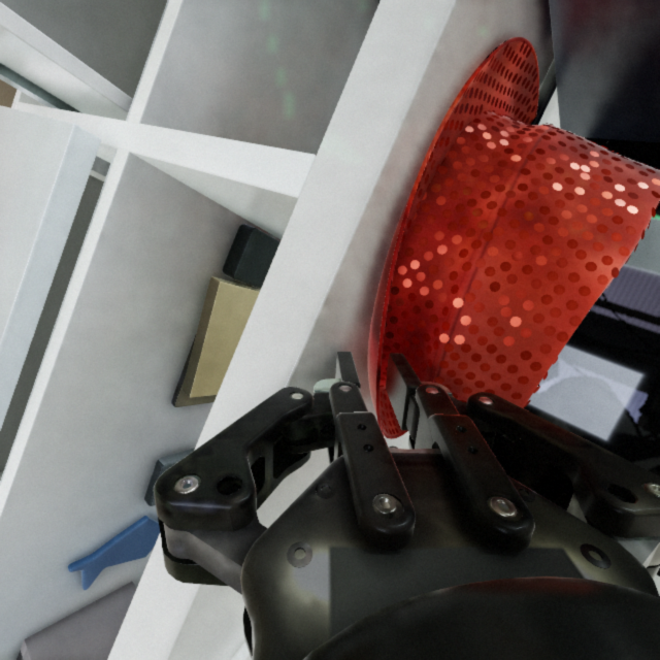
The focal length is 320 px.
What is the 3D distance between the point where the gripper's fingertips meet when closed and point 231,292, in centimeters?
20.9

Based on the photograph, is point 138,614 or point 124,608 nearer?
point 138,614

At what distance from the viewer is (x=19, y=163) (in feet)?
0.88

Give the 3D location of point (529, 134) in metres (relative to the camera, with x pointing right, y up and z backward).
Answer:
(0.107, 0.104, -0.173)

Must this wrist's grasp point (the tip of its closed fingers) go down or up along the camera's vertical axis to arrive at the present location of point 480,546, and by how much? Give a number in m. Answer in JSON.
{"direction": "down", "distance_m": 0.024}

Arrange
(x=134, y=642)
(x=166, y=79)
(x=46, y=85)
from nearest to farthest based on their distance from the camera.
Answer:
(x=134, y=642), (x=166, y=79), (x=46, y=85)

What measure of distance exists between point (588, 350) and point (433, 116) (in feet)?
0.90

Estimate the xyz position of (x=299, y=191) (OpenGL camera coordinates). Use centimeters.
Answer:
(-1.4, 6.4, -15.1)

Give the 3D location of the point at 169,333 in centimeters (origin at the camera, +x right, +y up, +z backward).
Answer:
(-15.9, -0.4, -32.1)

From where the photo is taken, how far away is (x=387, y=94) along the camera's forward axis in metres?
0.13

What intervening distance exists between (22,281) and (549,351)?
33.9 centimetres

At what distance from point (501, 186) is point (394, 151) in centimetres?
6.4

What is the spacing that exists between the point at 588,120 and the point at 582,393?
238 mm

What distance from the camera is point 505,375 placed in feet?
0.52

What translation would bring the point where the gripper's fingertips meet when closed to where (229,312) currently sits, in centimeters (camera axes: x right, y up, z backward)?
(-12.6, 3.9, -16.8)

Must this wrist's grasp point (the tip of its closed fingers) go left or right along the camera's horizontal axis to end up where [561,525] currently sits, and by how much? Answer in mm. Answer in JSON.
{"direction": "right", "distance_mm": 31}

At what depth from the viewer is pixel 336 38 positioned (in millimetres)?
335

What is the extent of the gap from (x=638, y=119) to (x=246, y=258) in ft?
1.13

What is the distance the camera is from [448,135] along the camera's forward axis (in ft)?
0.53

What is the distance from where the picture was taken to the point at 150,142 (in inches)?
8.69

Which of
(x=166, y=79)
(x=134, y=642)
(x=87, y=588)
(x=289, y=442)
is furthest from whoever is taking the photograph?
(x=87, y=588)

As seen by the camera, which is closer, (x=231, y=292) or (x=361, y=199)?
(x=361, y=199)

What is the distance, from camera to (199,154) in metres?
0.19

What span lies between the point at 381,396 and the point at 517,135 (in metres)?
0.18

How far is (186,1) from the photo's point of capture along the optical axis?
226 millimetres

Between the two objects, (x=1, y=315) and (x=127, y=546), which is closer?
(x=1, y=315)

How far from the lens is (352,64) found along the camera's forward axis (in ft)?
1.20
